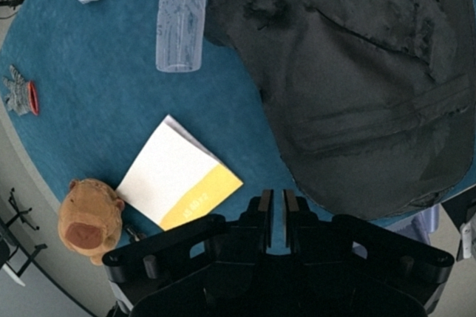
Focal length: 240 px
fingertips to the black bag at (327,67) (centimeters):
14
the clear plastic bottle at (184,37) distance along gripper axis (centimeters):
10
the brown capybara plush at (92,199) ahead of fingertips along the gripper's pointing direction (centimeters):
16
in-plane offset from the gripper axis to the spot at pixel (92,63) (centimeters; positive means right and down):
-29, -14
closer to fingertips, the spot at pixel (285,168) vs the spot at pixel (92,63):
spot at pixel (285,168)
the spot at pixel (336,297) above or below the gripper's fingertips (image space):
below
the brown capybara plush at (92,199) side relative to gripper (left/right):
left
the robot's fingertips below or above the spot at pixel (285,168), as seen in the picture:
below
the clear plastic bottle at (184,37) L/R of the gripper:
left
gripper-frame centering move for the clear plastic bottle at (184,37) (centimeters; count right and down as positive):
-10, -14
